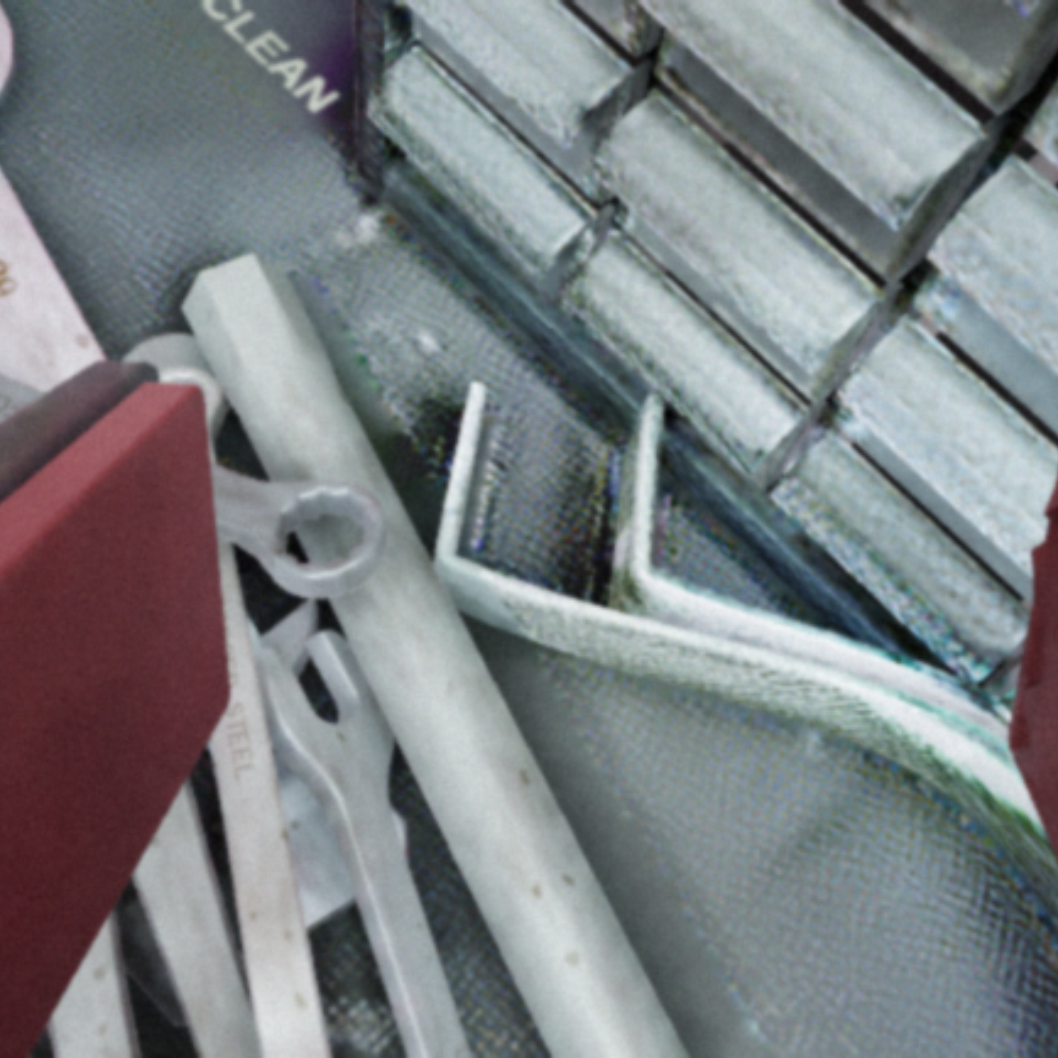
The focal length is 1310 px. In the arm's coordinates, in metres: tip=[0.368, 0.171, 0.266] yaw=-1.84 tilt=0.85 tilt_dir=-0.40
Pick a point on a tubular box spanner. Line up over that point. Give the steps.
Tubular box spanner: pixel (473, 748)
Spot straight below the gripper: (458, 923)
Error right in the picture ≈ -0.001 m
Error up in the picture ≈ 0.028 m
Picture right, in the arm's axes = (cos(yaw), sin(yaw)) = (cos(-1.84), sin(-1.84)) = (-0.266, -0.964)
Picture up, in the arm's axes = (-sin(yaw), cos(yaw)) = (0.964, -0.266)
Move = error right × picture right + error up × picture up = -0.001 × (-0.266, -0.964) + 0.028 × (0.964, -0.266) = (0.027, -0.006) m
New position = tip + move = (0.368, 0.171) + (0.027, -0.006) = (0.395, 0.165) m
Distance to move = √(0.027² + (-0.006)²) = 0.028 m
Already lined up (within 0.02 m)? 0.028 ≥ 0.02, so no
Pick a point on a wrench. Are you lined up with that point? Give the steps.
Wrench: pixel (336, 753)
Spot straight below the gripper: (458, 923)
Error right in the picture ≈ -0.025 m
Error up in the picture ≈ 0.025 m
Picture right, in the arm's axes = (cos(yaw), sin(yaw)) = (cos(-1.84), sin(-1.84)) = (-0.266, -0.964)
Picture up, in the arm's axes = (-sin(yaw), cos(yaw)) = (0.964, -0.266)
Move = error right × picture right + error up × picture up = -0.025 × (-0.266, -0.964) + 0.025 × (0.964, -0.266) = (0.031, 0.017) m
New position = tip + move = (0.368, 0.171) + (0.031, 0.017) = (0.399, 0.188) m
Distance to move = √(0.031² + 0.017²) = 0.035 m
Lined up (within 0.02 m)? 0.035 ≥ 0.02, so no
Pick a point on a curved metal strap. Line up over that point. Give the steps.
Curved metal strap: pixel (882, 694)
Spot straight below the gripper: (458, 923)
Error right in the picture ≈ 0.072 m
Error up in the picture ≈ 0.043 m
Picture right, in the arm's axes = (cos(yaw), sin(yaw)) = (cos(-1.84), sin(-1.84)) = (-0.266, -0.964)
Picture up, in the arm's axes = (-sin(yaw), cos(yaw)) = (0.964, -0.266)
Move = error right × picture right + error up × picture up = 0.072 × (-0.266, -0.964) + 0.043 × (0.964, -0.266) = (0.022, -0.081) m
New position = tip + move = (0.368, 0.171) + (0.022, -0.081) = (0.390, 0.090) m
Distance to move = √(0.022² + (-0.081)²) = 0.084 m
Already lined up (within 0.02 m)? 0.084 ≥ 0.02, so no
